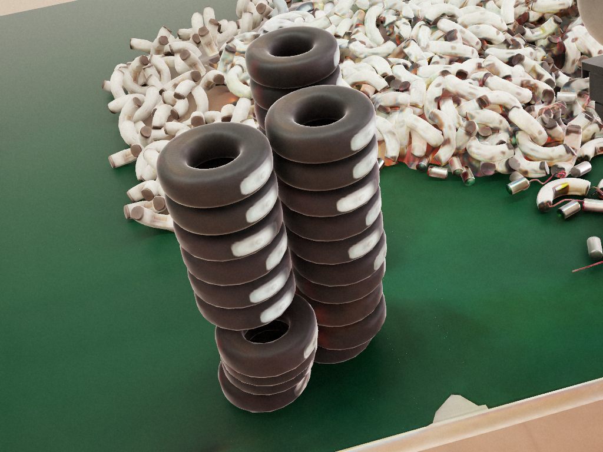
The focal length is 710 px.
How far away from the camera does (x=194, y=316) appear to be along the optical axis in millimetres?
607

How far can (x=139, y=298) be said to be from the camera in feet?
2.075

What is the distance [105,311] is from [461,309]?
30.5 cm

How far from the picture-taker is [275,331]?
534 mm

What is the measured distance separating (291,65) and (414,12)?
43.5 cm

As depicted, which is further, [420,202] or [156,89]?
[156,89]

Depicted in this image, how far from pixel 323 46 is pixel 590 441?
3.478ft

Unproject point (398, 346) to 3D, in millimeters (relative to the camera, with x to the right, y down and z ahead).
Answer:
(75, 93, 554)

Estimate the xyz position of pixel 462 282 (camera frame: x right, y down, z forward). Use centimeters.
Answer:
(13.5, 4.8, 59.8)

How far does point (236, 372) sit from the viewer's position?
48.3 centimetres

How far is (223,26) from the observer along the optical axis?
1.016 meters

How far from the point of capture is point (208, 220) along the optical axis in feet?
1.349

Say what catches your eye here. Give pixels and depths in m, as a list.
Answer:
- curved whitish tube (585, 154): 0.693 m
- ring (305, 109): 0.458 m

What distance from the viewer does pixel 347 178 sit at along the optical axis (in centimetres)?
43.6

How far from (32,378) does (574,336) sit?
0.426 meters

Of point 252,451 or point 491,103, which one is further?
point 491,103

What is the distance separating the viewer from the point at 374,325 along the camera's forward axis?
52.5cm

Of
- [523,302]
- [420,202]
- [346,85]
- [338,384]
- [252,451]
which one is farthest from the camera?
[346,85]
